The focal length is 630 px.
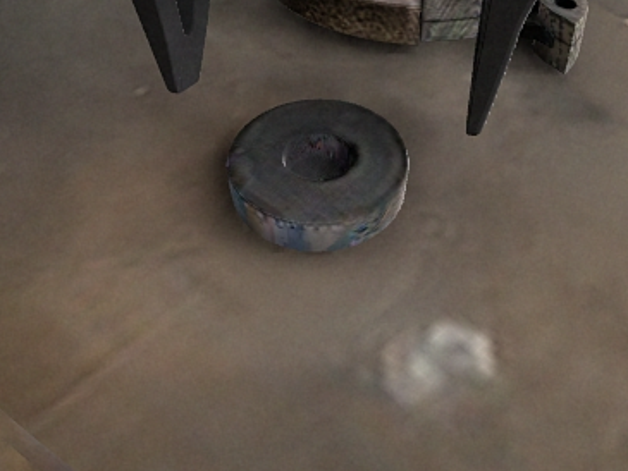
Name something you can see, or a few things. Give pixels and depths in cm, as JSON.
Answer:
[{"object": "dark ring-shaped disc", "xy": [336, 165], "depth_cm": 16.8}]

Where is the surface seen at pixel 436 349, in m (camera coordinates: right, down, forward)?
(0.027, 0.025, 0.136)

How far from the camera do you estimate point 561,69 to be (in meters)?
0.195

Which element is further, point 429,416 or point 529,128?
point 529,128

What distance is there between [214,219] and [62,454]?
7.1 cm

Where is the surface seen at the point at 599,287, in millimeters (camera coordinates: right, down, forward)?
(70, 14, 144)

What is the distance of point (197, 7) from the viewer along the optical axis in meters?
0.158

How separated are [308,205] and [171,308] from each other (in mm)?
40

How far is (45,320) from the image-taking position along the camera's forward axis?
14.0 cm

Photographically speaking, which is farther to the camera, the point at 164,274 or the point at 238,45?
the point at 238,45

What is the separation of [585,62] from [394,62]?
0.069 meters

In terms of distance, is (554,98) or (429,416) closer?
(429,416)

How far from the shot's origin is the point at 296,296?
0.145 metres

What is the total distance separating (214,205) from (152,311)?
0.036 m

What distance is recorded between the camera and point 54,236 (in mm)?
157

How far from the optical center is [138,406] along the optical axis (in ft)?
0.417

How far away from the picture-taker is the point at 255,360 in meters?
0.135

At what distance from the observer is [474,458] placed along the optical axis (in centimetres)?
11.9
